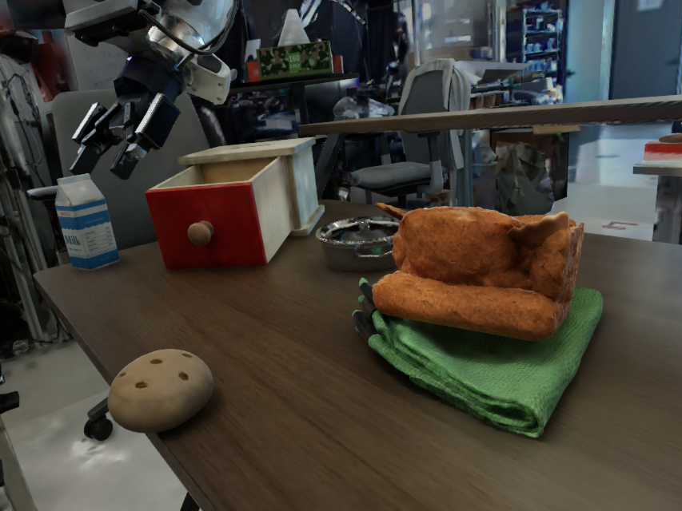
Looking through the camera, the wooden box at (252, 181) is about 47.2 centimetres away.
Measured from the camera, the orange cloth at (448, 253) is 25.7 centimetres away.
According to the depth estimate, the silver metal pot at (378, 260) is 44.8 centimetres from the camera.
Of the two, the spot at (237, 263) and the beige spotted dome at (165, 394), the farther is the spot at (237, 263).
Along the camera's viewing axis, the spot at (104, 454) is 133.4 centimetres out.
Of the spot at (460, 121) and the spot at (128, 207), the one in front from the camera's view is the spot at (460, 121).
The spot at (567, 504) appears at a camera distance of 18.4 centimetres.
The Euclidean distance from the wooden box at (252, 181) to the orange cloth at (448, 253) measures 26.9 centimetres.
